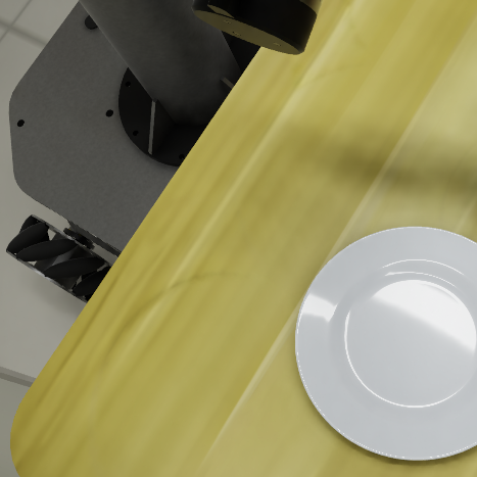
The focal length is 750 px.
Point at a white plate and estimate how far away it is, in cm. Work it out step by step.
Position in the image: (429, 301)
Edges: (416, 226), (416, 460)
Apparent span = 460 - 226 = 234 px
Actual span: about 14.4 cm
Depth = focal length * actual span / apparent span = 750 * 14.4 / 234 = 46.2 cm
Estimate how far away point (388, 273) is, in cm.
47.8
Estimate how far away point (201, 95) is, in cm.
99.4
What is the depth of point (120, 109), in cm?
110.0
